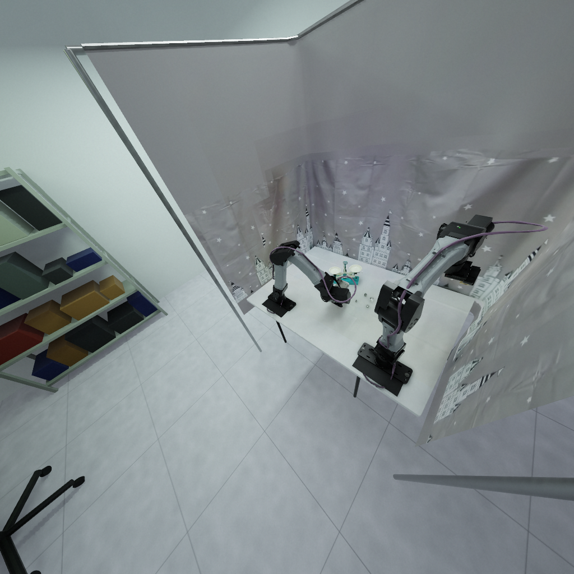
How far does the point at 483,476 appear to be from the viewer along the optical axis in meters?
0.378

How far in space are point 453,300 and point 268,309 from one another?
38.20 inches

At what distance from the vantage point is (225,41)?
25.12 inches

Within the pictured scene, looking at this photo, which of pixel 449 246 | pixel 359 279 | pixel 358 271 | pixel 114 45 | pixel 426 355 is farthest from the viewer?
pixel 359 279

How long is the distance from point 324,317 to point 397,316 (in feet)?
1.719

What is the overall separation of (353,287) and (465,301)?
1.701 feet

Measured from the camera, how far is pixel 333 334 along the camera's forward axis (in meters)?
0.883

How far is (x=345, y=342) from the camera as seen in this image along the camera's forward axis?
2.762ft

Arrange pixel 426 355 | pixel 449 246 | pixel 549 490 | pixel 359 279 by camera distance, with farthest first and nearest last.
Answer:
pixel 359 279 → pixel 426 355 → pixel 449 246 → pixel 549 490

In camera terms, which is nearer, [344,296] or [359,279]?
[344,296]

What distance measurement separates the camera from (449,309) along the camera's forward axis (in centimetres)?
85.6

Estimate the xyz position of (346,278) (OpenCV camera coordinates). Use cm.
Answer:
(37.7, -5.5, 111.7)

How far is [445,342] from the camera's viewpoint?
755 millimetres

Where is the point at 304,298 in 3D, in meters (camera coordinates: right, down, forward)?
(0.106, 0.071, 1.097)

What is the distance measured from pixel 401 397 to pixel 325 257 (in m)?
0.958

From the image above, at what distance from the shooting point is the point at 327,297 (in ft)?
2.760

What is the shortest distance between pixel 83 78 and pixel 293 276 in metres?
1.125

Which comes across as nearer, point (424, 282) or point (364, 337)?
point (424, 282)

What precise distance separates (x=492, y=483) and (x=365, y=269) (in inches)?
38.23

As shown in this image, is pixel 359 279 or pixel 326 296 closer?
pixel 326 296

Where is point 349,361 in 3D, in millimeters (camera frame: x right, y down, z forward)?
(274, 328, 777)

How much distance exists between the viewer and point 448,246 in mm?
418

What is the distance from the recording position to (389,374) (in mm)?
704
